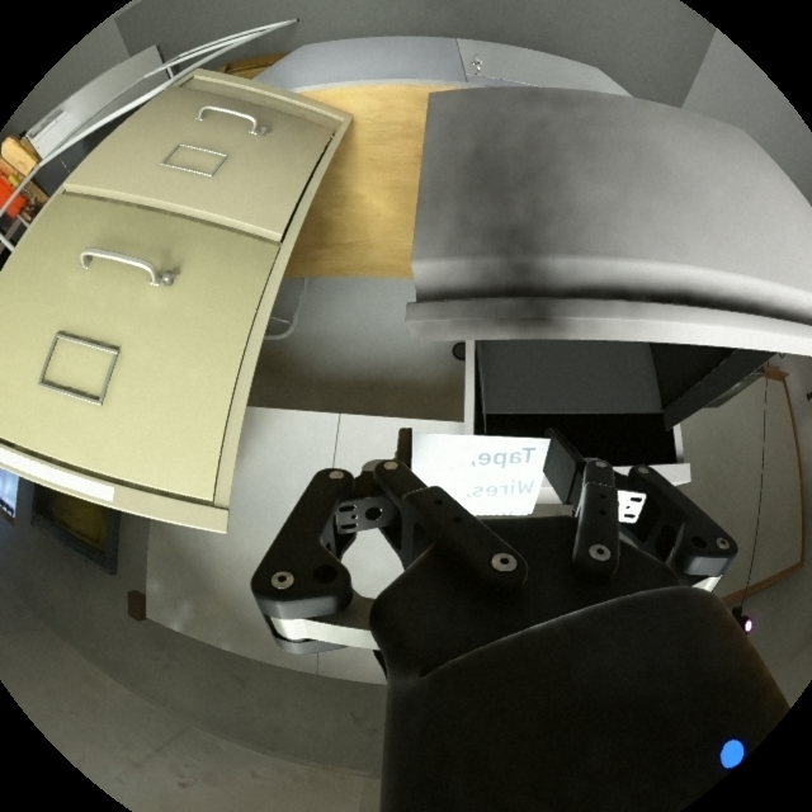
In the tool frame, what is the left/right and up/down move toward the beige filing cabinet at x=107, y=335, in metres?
Left 0.334 m, up 0.058 m.
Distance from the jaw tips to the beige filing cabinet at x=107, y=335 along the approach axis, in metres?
Roughly 0.087 m.
